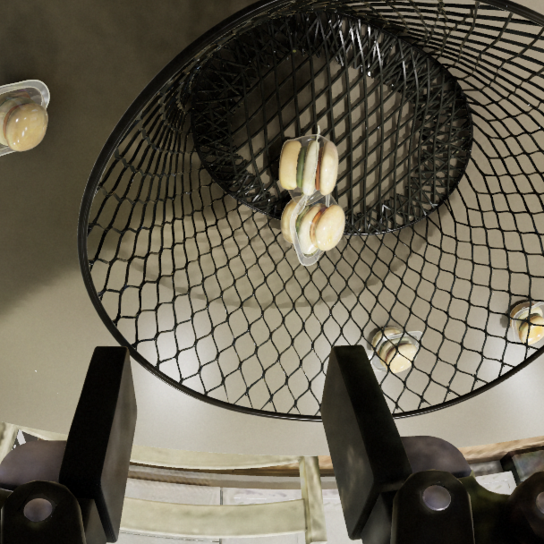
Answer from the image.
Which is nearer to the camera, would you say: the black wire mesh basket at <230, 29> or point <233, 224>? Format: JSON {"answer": "black wire mesh basket at <230, 29>"}
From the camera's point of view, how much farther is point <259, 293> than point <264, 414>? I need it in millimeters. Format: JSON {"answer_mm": 100}
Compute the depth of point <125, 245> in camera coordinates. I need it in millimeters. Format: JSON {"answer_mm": 264}
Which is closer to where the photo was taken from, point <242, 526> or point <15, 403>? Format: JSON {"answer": "point <15, 403>"}
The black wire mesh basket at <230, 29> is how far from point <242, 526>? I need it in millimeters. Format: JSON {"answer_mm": 608}
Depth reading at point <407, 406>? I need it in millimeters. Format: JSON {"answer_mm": 400}
